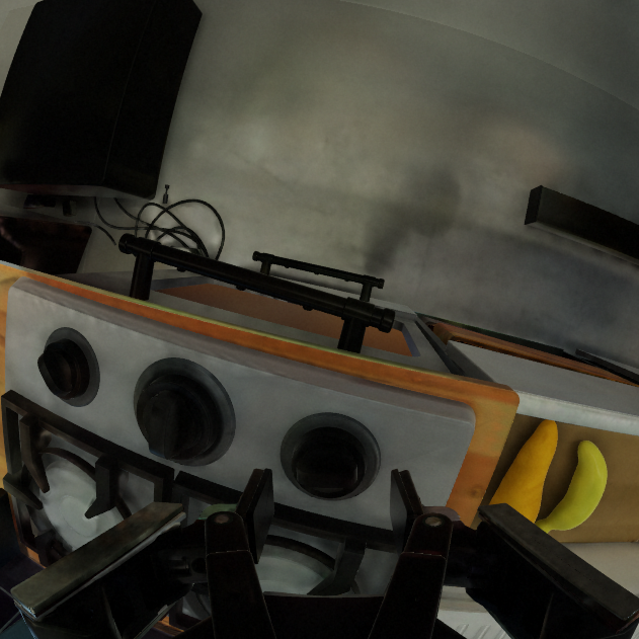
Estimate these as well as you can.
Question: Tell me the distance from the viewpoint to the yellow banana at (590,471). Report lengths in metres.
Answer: ~0.242 m

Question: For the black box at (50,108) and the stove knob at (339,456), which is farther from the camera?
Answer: The black box

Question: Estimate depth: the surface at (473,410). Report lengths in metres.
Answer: ~0.191 m

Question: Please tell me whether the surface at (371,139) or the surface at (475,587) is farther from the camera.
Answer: The surface at (371,139)

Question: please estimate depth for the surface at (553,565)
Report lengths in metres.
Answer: ~0.070 m

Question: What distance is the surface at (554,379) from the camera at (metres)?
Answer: ~0.262 m

